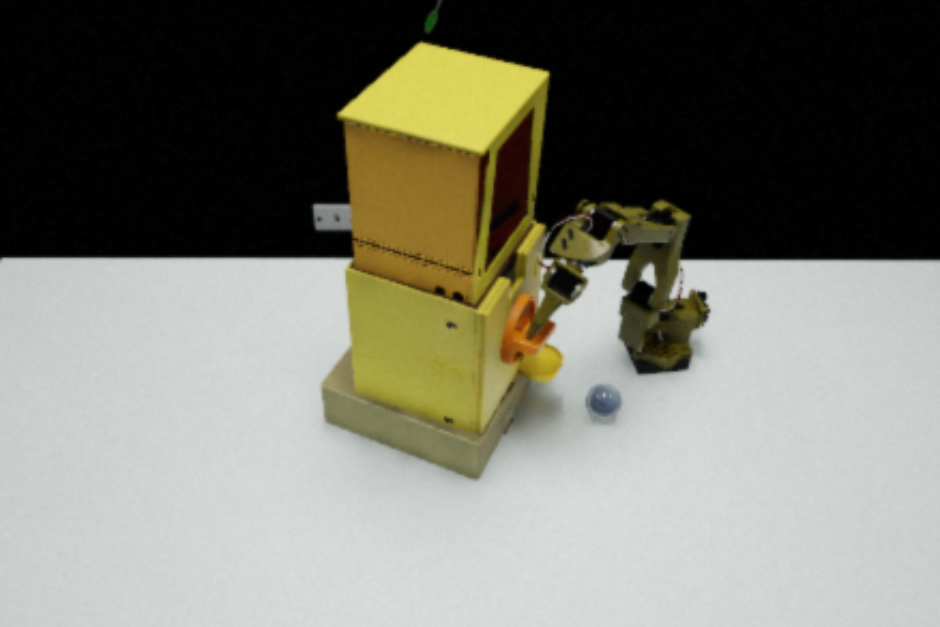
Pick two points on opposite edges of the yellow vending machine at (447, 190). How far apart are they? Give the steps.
Real size ≈ 44.9 cm
Edge pixels: (440, 47), (460, 429)
Size in the image = √((460 − 440)² + (429 − 47)²) = 383 px
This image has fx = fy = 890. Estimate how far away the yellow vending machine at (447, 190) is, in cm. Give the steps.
Depth = focal length × real size ÷ size in the image = 890 × 44.9 ÷ 383 = 104.3 cm
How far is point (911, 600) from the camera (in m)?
1.073
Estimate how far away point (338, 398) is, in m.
1.185
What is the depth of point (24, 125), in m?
2.273
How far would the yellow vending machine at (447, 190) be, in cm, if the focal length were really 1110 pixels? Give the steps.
Depth = focal length × real size ÷ size in the image = 1110 × 44.9 ÷ 383 = 130.1 cm
